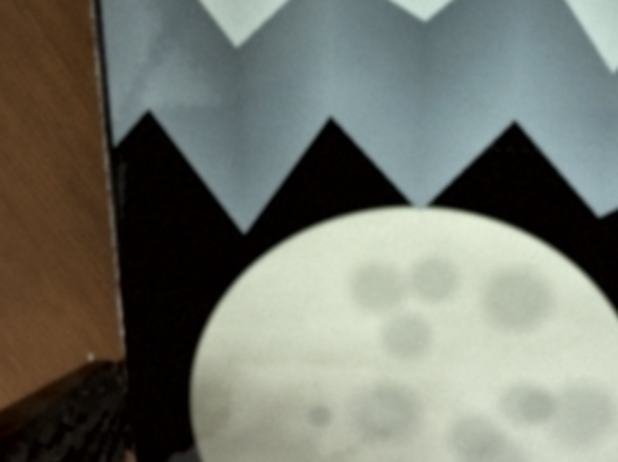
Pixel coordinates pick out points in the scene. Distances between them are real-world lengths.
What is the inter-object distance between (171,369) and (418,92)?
0.046 meters

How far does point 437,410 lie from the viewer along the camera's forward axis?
9.0cm

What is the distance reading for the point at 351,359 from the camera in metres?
0.089

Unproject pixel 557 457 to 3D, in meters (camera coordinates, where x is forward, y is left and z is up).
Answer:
(0.090, -0.031, -0.028)

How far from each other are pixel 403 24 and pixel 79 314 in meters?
0.129

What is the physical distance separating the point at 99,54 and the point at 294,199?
2.6 centimetres

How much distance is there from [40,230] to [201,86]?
0.107m

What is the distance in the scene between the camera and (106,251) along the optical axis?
0.565 ft

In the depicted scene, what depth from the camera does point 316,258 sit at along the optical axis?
0.084 meters

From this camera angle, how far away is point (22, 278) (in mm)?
178

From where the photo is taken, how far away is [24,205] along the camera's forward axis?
172 mm

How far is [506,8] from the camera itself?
0.230 ft

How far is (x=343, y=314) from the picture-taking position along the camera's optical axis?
8.7 cm

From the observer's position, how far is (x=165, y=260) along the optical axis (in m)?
0.087

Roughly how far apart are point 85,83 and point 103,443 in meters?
0.090

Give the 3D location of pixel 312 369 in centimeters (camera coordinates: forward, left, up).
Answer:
(9.0, -0.1, -1.6)

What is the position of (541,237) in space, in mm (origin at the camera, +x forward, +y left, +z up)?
(79, -26, -1)
